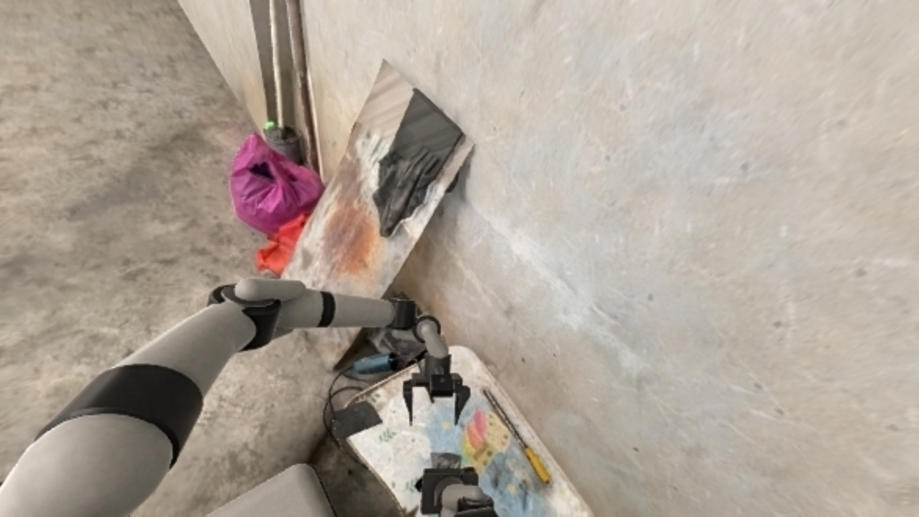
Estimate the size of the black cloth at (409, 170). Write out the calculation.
Actual span ≈ 33.9 cm
Opposite edges: (379, 236), (439, 109)
Span in the image = sqrt((439 - 379)^2 + (236 - 109)^2) = 140 px
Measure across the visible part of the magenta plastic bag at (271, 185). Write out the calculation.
Actual span ≈ 28.9 cm
Opposite edges: (246, 223), (289, 159)
Span in the image = sqrt((289 - 246)^2 + (223 - 159)^2) = 77 px
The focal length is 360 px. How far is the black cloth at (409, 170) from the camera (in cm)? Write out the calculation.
Distance = focal length * actual span / span in the image = 360 * 33.9 / 140 = 87.2 cm
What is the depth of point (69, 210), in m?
1.215
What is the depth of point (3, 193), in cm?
118.8
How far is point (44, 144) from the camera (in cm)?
134.7
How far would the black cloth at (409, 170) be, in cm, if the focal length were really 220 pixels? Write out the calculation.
Distance = focal length * actual span / span in the image = 220 * 33.9 / 140 = 53.3 cm
